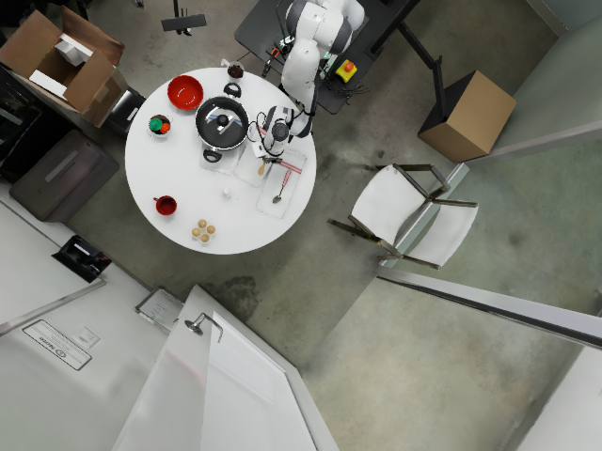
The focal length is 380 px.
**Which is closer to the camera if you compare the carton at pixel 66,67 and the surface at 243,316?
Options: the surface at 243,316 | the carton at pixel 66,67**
the carton at pixel 66,67

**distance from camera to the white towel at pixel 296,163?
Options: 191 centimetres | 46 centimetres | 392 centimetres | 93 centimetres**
191 centimetres

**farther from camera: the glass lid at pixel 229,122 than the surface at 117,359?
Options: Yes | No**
Yes

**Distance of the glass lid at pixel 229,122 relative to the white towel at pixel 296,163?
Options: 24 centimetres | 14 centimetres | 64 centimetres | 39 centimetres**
39 centimetres

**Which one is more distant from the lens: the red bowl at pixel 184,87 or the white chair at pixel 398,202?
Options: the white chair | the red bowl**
the white chair

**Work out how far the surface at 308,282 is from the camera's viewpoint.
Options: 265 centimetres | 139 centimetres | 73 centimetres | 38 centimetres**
265 centimetres

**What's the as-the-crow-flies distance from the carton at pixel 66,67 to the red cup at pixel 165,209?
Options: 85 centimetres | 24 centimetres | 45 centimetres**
85 centimetres

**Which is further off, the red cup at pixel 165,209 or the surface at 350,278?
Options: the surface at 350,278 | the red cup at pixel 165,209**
the surface at 350,278

